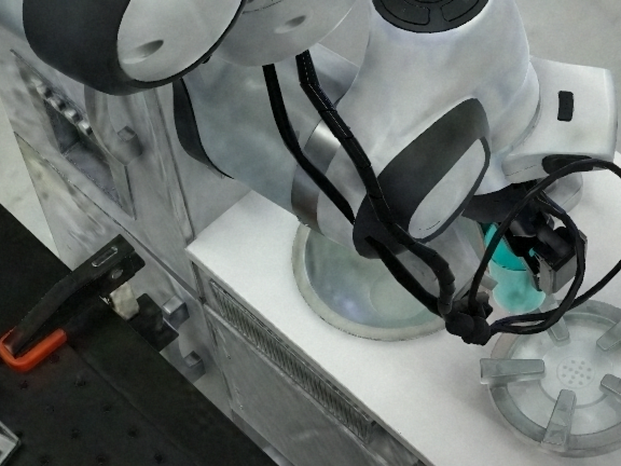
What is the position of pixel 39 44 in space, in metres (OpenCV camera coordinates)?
(-0.107, -0.075, 0.819)

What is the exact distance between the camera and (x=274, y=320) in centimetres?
161.6

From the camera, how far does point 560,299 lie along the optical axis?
160.0 cm

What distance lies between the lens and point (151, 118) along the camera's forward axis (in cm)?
152.9

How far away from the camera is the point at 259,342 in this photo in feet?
5.487

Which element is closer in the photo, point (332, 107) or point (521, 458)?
point (332, 107)

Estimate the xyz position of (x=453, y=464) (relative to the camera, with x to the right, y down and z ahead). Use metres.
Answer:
(0.105, 0.171, 1.530)

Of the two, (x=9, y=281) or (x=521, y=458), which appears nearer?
(x=9, y=281)

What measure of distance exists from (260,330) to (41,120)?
0.902ft

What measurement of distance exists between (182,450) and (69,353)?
0.100 m

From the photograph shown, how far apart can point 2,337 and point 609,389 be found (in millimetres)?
470

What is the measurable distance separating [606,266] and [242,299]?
28.6cm

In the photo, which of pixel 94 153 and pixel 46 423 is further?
pixel 94 153

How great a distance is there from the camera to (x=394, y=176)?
1160 millimetres

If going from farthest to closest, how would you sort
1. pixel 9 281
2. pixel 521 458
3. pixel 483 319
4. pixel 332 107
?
pixel 521 458
pixel 9 281
pixel 483 319
pixel 332 107

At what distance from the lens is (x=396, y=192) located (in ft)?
3.813

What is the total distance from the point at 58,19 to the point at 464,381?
820 millimetres

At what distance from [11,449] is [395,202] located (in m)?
0.291

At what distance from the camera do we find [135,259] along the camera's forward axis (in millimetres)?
1323

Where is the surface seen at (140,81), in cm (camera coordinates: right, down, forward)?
(-6.8, -6.1, 83.1)

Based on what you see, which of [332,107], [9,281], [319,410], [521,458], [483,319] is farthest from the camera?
[319,410]

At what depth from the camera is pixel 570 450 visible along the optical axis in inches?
59.62

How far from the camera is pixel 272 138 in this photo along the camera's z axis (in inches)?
46.89
